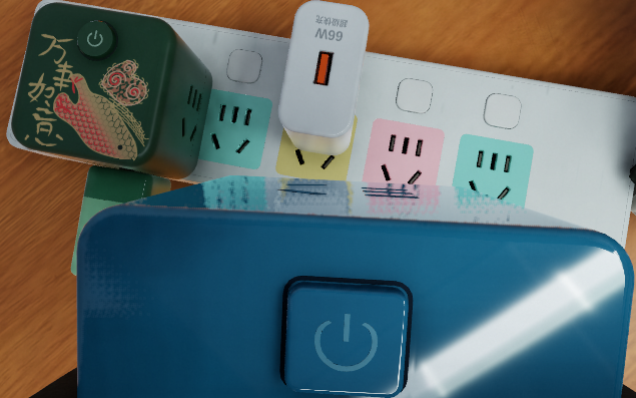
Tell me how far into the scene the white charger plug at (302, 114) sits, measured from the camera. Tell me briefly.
185 millimeters.
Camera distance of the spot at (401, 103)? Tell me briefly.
Roughly 235 millimeters.
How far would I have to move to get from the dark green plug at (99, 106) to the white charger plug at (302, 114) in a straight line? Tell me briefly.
Somewhere around 76 millimeters.
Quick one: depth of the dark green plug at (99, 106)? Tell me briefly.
Roughly 184 millimeters.
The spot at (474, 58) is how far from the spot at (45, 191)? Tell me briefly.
244 millimeters or so.
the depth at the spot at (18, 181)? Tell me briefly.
Around 273 millimeters.
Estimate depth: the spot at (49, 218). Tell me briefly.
270 millimeters.
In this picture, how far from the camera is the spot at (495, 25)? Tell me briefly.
It's roughly 265 millimeters from the lens.
